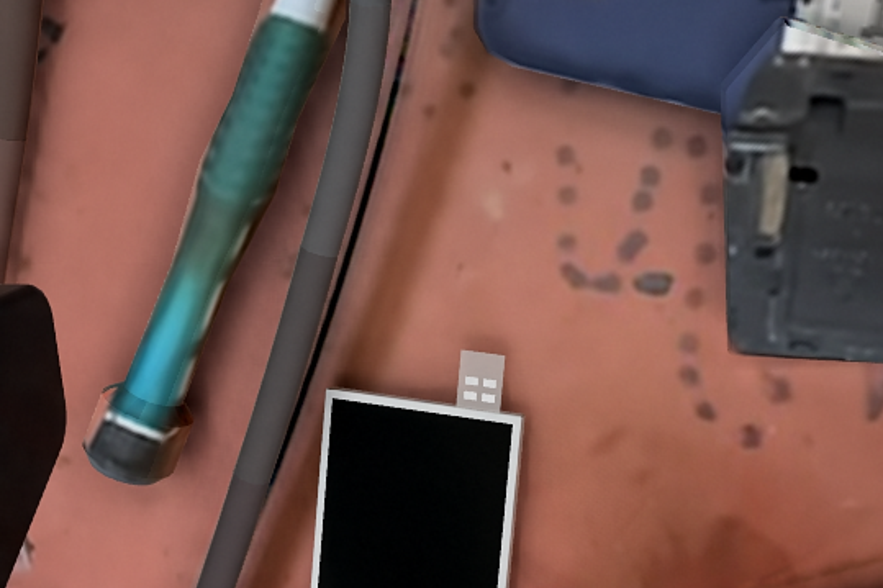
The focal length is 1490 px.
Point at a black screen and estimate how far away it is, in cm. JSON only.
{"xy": [451, 508], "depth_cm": 23.1}
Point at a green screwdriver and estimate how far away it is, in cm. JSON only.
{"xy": [185, 308], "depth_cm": 22.8}
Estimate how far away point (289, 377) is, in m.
0.221
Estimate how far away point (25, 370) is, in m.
0.089
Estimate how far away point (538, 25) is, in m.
0.217
